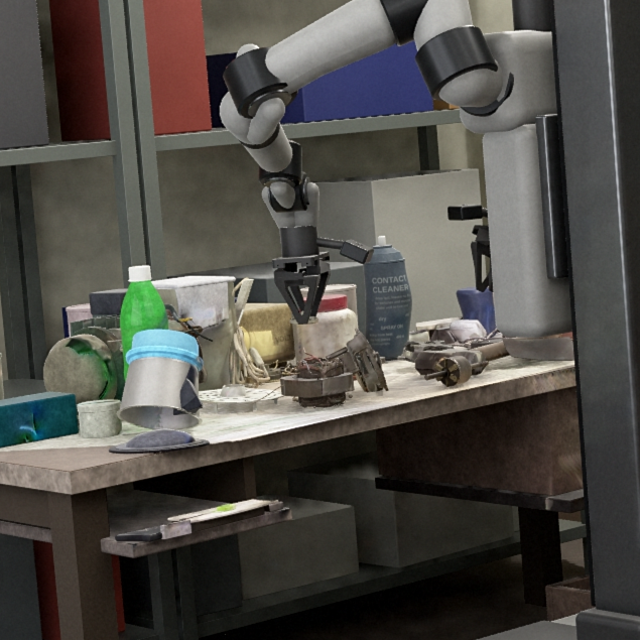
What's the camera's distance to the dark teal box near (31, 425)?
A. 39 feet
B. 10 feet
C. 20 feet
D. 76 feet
B
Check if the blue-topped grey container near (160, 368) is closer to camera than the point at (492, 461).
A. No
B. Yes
B
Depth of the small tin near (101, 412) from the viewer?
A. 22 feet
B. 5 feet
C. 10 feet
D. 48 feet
C
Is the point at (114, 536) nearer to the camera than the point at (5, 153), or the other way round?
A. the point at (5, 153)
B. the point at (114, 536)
B
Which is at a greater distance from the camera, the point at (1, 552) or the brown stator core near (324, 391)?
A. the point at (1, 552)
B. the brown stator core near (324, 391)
A
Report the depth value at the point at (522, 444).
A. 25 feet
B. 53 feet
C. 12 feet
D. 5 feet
C
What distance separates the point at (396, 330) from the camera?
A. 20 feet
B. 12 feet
B
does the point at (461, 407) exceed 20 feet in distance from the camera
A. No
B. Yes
A
